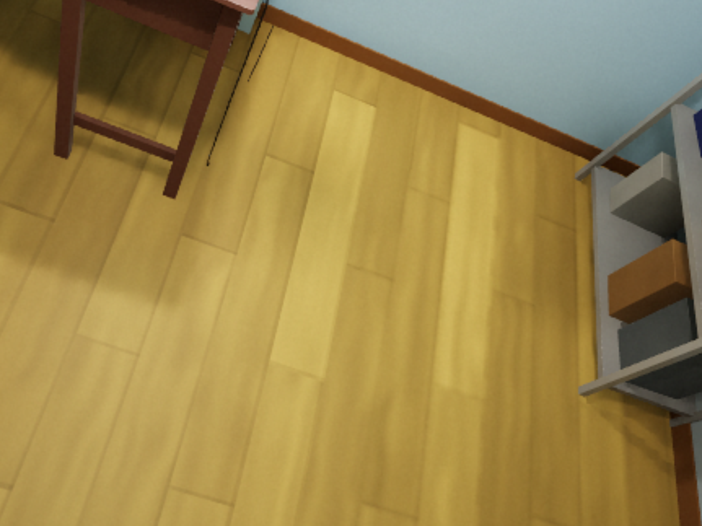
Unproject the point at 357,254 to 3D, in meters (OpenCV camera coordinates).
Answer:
(0.019, -0.028, 2.388)

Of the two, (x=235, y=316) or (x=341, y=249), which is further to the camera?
(x=341, y=249)

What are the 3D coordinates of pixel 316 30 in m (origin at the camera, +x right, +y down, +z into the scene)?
(-0.142, -0.942, 2.716)

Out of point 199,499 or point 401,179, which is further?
point 401,179

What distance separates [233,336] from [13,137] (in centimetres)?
94.6

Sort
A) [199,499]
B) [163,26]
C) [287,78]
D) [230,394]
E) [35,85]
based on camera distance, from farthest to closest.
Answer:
[287,78], [35,85], [230,394], [199,499], [163,26]

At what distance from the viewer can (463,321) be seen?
8.031 ft

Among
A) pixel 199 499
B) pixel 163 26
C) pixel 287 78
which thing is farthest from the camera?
pixel 287 78

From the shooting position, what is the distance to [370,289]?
7.697ft

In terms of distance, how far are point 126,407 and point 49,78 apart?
1.16 meters

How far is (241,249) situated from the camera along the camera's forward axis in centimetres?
220.4

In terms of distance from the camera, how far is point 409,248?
2.50m

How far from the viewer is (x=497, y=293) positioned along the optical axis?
257.0 cm

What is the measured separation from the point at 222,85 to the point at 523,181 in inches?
51.66

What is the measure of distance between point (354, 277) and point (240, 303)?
0.43 m

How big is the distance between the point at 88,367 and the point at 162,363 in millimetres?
208

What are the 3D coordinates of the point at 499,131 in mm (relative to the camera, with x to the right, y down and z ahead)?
(633, -570, 2984)

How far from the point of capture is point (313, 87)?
2660mm

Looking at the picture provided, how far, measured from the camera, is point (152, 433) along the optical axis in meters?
1.83

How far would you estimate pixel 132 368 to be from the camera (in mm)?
1884

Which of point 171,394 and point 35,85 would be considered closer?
point 171,394

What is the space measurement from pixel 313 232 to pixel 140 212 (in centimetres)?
59.9

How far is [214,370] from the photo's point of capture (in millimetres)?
1984
